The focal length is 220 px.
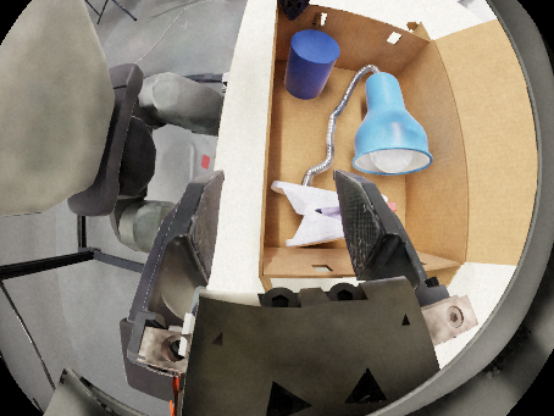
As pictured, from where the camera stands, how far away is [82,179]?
15.6 centimetres

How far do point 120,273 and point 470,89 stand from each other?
141.6 cm

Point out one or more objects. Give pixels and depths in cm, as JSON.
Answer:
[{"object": "pen cup", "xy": [311, 59], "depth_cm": 16.9}, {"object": "desk lamp", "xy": [381, 137], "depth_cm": 17.3}]

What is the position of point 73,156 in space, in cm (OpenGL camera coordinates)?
(-18.1, 4.4, -13.0)

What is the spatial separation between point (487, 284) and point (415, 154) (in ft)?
1.079

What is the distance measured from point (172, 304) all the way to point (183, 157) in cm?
107.0

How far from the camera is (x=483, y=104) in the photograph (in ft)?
0.397

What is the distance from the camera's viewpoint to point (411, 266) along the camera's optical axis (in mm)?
52

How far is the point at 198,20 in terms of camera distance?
40.35 inches

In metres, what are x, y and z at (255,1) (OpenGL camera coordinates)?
(-0.035, 0.350, -0.250)

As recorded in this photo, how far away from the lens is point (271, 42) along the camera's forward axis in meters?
0.248

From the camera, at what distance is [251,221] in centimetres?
23.7

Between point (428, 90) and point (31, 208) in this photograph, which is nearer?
point (31, 208)

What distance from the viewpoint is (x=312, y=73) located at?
0.188 meters

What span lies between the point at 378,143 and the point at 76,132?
0.271m

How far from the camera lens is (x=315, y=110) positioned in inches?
9.58

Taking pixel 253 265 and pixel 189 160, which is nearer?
pixel 253 265
